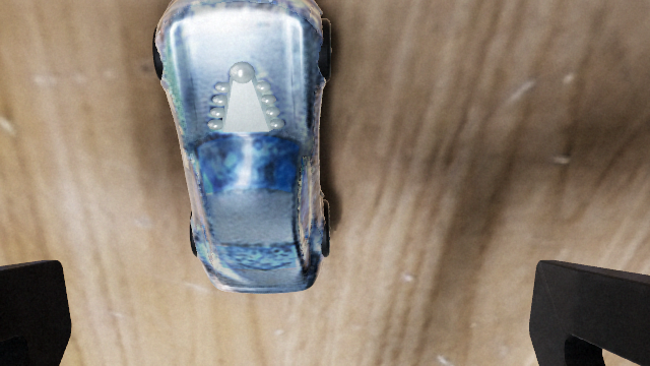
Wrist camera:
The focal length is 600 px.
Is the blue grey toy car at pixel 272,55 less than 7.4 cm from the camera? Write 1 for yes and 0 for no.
0
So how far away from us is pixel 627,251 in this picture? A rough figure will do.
16 cm
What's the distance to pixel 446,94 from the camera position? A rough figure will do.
13 cm
